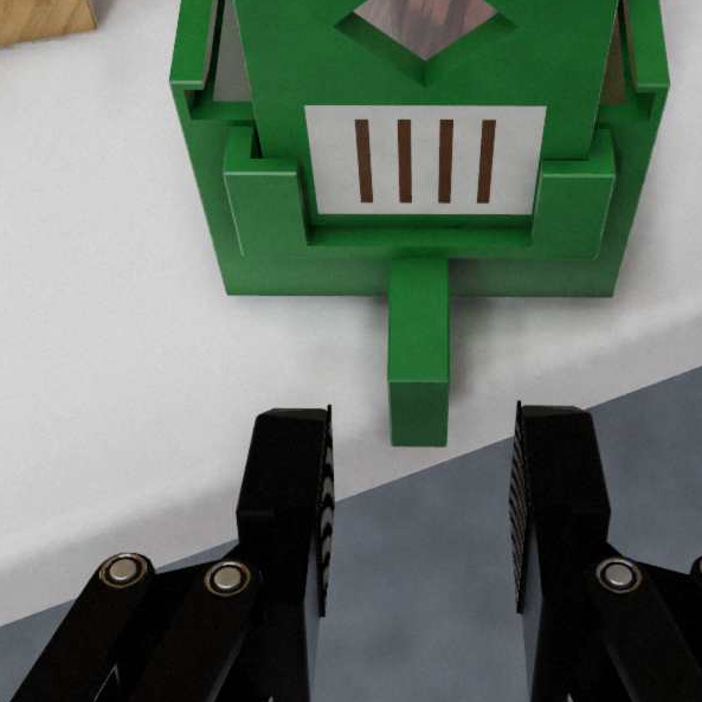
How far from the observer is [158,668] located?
114 mm

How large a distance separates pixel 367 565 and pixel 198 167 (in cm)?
66.3

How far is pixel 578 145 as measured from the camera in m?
0.142

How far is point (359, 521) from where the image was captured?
81.3 cm

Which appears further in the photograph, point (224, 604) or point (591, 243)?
point (591, 243)

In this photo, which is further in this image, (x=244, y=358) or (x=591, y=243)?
(x=244, y=358)

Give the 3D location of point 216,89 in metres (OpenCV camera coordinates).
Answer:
(-0.017, -0.033, 0.153)

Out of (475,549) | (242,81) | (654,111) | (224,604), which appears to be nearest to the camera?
(224,604)

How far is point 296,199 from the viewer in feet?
0.494

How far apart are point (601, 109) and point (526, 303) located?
0.044 m

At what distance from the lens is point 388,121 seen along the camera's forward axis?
0.459ft

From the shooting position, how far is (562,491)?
0.420ft

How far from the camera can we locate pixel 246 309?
18.7 centimetres

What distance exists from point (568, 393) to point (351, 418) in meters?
0.038

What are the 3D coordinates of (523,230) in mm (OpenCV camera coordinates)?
(23, -16, 159)

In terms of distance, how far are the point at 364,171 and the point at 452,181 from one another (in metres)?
0.011

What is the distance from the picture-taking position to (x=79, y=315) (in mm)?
188
